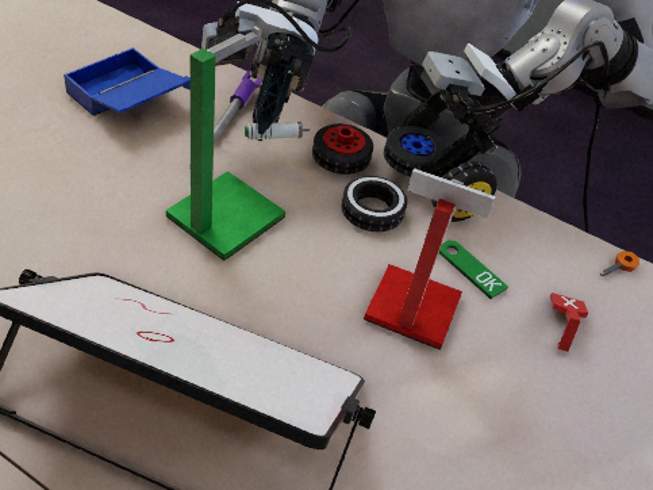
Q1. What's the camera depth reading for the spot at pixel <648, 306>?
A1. about 822 millimetres

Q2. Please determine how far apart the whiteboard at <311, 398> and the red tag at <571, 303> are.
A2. about 334 millimetres

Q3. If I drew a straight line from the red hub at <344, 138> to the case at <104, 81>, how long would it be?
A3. about 321 millimetres

